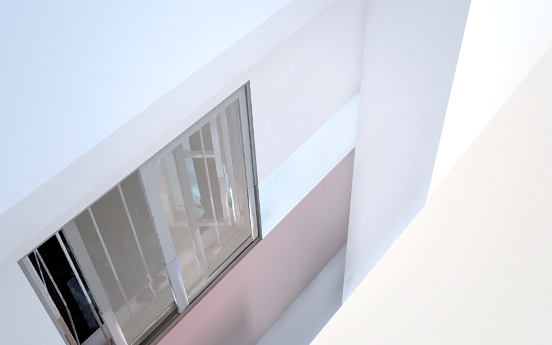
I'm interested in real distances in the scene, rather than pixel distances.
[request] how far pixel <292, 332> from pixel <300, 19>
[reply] My estimate is 3.07 m.
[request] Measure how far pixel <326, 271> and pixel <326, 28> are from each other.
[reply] 2.29 m
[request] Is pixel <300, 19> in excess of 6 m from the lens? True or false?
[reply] False.
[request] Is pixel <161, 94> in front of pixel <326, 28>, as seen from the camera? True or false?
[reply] True.
